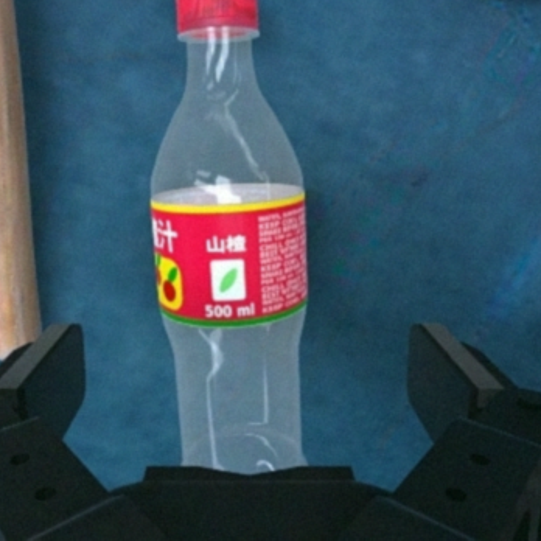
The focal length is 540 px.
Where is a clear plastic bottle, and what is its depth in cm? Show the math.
Location: (212, 227)
Edge pixels: (155, 253), (305, 247)
Apparent size = sqrt((305 - 155)^2 + (253 - 247)^2) = 150 px
True size: about 5.9 cm
Depth = focal length * true size / apparent size = 540 * 5.9 / 150 = 21.2 cm
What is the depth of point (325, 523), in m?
0.069
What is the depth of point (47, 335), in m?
0.129
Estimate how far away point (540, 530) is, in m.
0.092
